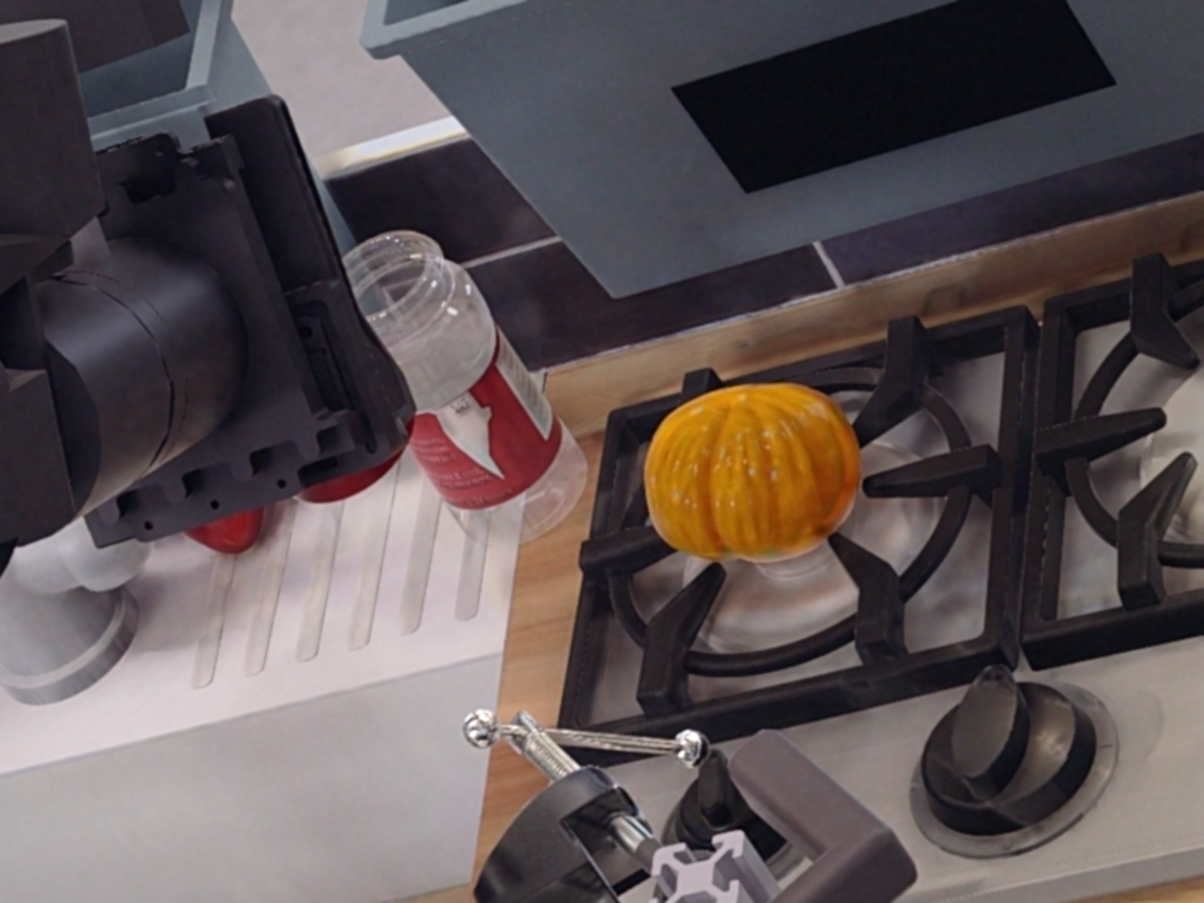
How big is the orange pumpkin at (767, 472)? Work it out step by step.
Physical size ≈ 6.0 cm
Endpoints: (644, 472), (861, 472)
Size in the image = 861 - 644 = 217 px
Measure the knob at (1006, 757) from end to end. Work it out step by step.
Physical size ≈ 4.7 cm
Endpoints: (946, 827), (1062, 694)
Size in the image = √((1062 - 946)² + (827 - 694)²) = 176 px
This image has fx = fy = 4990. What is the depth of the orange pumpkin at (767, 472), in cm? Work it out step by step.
Depth = focal length × physical size / size in the image = 4990 × 6.0 / 217 = 138.0 cm
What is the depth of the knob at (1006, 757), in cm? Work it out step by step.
Depth = focal length × physical size / size in the image = 4990 × 4.7 / 176 = 133.3 cm
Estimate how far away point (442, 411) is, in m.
1.461
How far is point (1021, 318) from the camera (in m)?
1.427
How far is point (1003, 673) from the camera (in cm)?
131.7
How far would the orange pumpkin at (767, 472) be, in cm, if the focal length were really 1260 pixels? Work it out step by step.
Depth = focal length × physical size / size in the image = 1260 × 6.0 / 217 = 34.8 cm
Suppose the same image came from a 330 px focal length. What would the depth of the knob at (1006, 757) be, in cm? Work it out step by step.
Depth = focal length × physical size / size in the image = 330 × 4.7 / 176 = 8.8 cm
